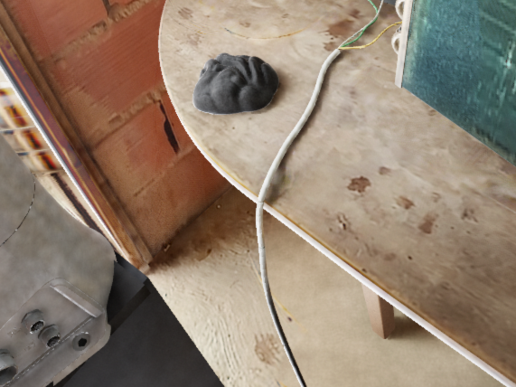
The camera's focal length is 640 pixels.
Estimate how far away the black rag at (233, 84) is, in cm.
76.0
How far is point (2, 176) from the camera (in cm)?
47.6
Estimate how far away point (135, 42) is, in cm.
122.5
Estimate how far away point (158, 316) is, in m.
0.66
